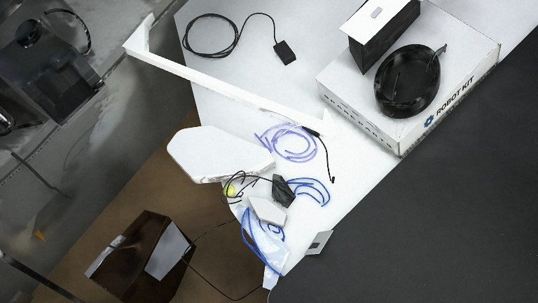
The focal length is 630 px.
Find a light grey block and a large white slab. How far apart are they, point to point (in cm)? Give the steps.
Light grey block: pixel (259, 205), depth ~ 178.3 cm
Large white slab: pixel (223, 155), depth ~ 187.0 cm
Offset in the image plane ~ 17.8 cm
Depth offset = 187.0 - 178.3 = 8.7 cm
Straight-line distance = sqrt(offset in the image plane**2 + depth offset**2) = sqrt(17.8**2 + 8.7**2) = 19.8 cm
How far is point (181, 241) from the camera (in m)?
2.23
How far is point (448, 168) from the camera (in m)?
1.72
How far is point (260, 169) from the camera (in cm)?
184.2
